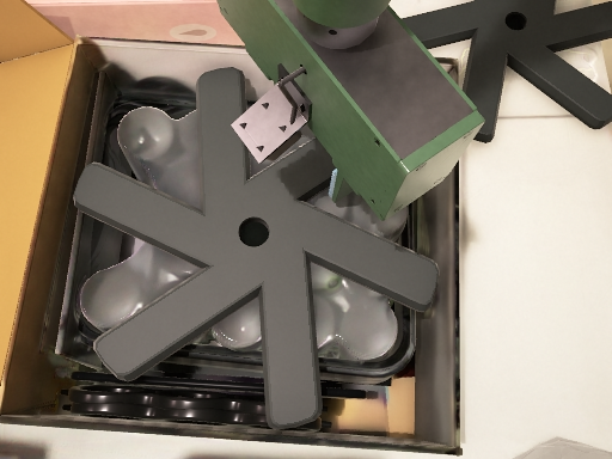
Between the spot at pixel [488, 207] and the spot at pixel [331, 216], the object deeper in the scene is the spot at pixel [488, 207].
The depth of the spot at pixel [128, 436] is 0.472 m.
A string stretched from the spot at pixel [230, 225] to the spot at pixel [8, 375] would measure 0.163 m.
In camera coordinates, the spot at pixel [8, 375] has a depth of 0.370 m.
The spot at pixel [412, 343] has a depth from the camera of 0.426 m.
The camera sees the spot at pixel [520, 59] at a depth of 0.564 m.
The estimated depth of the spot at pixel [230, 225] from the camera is 0.412 m.
